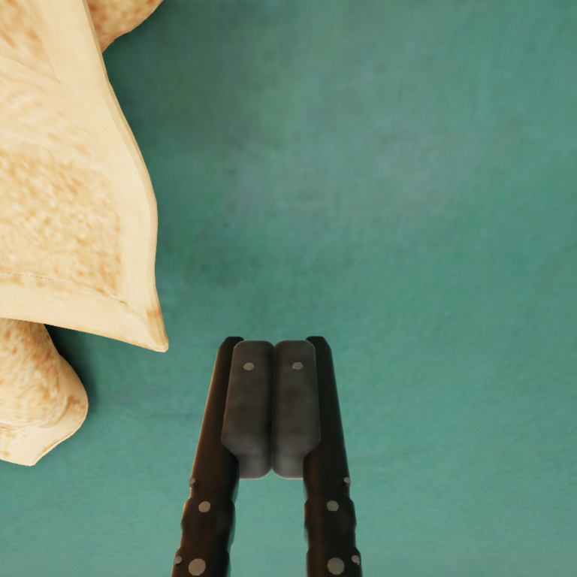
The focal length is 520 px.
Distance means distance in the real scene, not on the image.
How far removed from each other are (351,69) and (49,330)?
152 mm

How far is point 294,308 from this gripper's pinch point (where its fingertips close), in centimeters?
7.9

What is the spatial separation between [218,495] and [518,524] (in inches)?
10.41

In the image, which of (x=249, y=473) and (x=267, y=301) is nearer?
(x=249, y=473)

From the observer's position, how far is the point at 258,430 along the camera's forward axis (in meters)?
0.096

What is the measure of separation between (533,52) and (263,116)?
0.081 metres

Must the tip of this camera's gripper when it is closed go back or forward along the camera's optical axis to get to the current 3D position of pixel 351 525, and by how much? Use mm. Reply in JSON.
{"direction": "back", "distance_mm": 42}

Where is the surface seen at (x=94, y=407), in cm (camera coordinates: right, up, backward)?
(-8.8, -5.4, -23.5)

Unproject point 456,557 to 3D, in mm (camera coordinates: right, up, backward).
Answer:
(100, -161, -309)

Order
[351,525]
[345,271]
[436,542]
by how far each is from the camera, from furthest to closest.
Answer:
[436,542]
[345,271]
[351,525]

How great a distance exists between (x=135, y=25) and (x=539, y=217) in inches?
5.59

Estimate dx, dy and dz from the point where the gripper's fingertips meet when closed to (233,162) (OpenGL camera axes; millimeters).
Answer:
(-20, 56, -44)

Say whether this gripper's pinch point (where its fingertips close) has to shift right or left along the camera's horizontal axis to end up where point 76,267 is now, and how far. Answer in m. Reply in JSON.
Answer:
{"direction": "left", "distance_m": 0.056}

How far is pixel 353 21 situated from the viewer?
146mm

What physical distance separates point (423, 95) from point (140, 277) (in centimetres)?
10.1

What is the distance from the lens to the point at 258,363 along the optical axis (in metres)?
0.111

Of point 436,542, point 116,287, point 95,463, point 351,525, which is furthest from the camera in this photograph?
point 436,542

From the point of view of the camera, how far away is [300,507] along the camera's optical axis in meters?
0.279

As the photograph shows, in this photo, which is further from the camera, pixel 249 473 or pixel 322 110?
pixel 322 110

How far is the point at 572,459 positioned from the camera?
25.6 cm

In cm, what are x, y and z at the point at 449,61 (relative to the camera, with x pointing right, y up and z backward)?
(4.7, 6.7, -15.2)

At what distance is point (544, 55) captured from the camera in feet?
0.496

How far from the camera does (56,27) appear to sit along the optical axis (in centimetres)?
7.4

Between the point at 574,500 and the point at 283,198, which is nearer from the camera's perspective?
the point at 283,198

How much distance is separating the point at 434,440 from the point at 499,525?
0.285 feet

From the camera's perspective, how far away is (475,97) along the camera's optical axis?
0.158 m

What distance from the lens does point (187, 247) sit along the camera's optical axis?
18.8 cm
